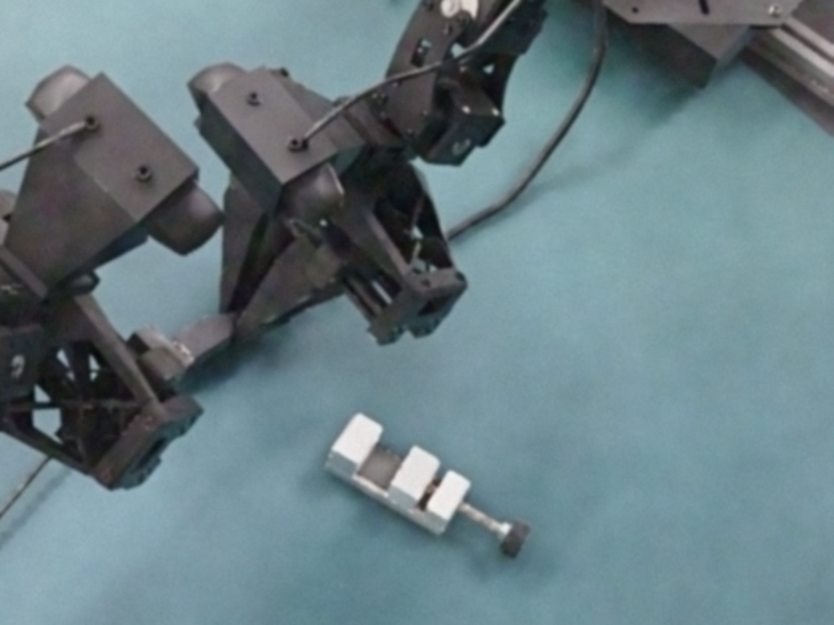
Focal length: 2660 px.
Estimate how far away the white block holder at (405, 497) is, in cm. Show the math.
Real size ≈ 10.2 cm
Edges: (339, 439), (521, 546)
Size in the image = √((521 - 339)² + (546 - 439)²) = 211 px
Depth = focal length × real size / size in the image = 2660 × 10.2 / 211 = 128.6 cm
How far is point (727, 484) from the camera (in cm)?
133.6
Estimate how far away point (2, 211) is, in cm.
112.5
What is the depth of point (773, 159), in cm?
145.1
